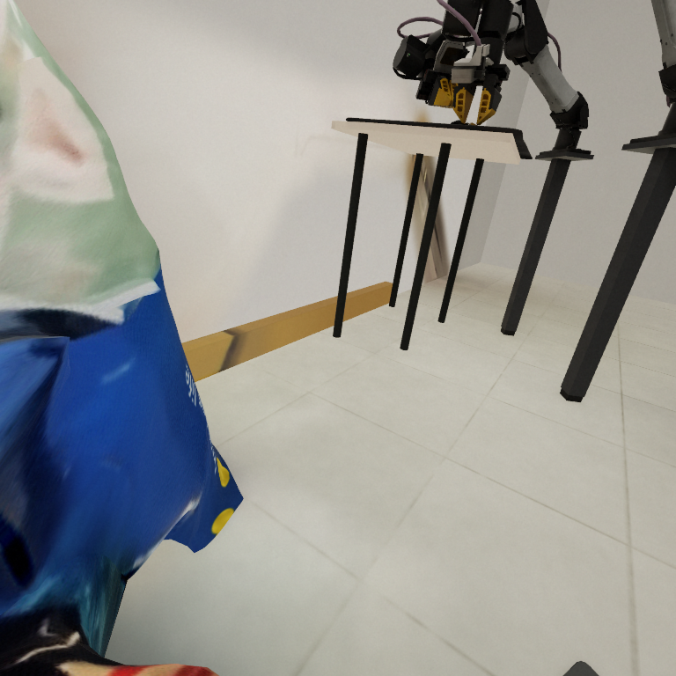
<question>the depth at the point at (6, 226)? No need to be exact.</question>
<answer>0.29 m.</answer>
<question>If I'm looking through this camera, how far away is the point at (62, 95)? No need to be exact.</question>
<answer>0.34 m.</answer>
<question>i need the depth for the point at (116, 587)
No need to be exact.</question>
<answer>0.36 m.</answer>
